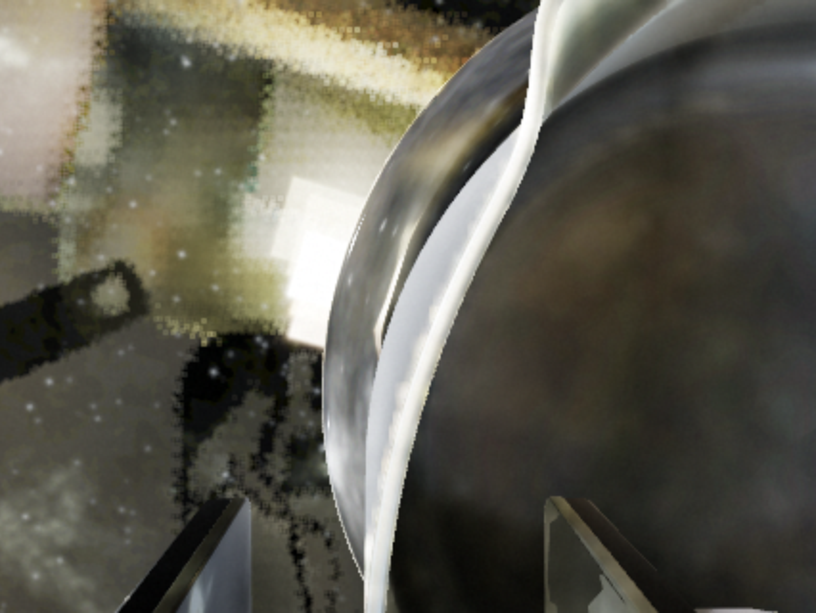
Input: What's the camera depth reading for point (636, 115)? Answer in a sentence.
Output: Point (636, 115) appears at a camera distance of 151 millimetres.
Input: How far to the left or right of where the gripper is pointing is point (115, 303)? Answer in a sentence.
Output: The TCP must translate sideways to align with point (115, 303), by 75 millimetres left.
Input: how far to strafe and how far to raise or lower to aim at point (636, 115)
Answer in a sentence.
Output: The sideways and vertical offset from the gripper's axis to point (636, 115) is 59 millimetres right and 82 millimetres up.
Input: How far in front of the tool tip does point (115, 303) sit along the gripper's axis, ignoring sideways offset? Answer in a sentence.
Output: Along the tool axis, point (115, 303) sits beyond the tool tip by 76 millimetres.
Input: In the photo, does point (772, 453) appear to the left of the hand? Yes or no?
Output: No.
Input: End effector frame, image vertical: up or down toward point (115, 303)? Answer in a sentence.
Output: In the camera picture, the vertical way to aim at point (115, 303) is up.
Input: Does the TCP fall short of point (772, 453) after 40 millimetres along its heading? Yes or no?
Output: Yes.
